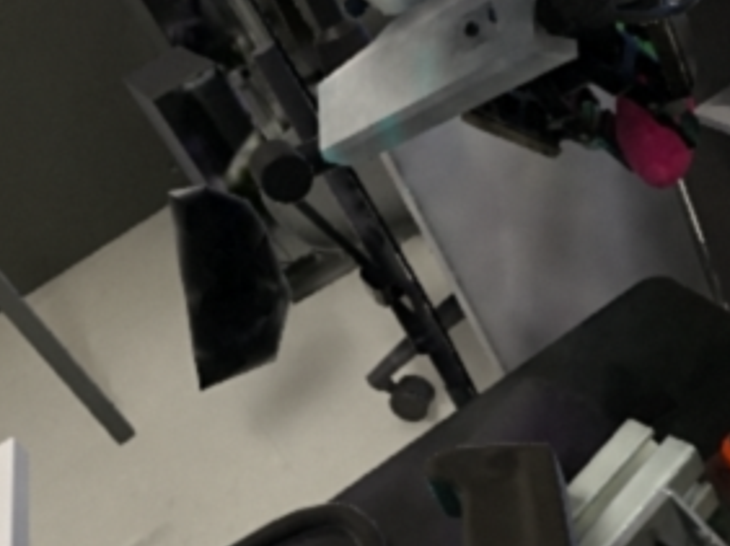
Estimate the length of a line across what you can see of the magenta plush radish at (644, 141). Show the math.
Physical span ≈ 5.1 cm
Opposite edges: (616, 113), (680, 178)
Span in pixels = √((680 - 616)² + (178 - 113)²) = 91 px
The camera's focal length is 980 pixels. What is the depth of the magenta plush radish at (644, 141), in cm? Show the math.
Depth = focal length × physical span / span in pixels = 980 × 5.1 / 91 = 54.9 cm
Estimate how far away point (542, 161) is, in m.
0.701
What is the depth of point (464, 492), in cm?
37.2
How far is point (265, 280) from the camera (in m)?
1.739
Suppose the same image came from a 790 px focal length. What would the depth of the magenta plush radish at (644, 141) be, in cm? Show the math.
Depth = focal length × physical span / span in pixels = 790 × 5.1 / 91 = 44.3 cm
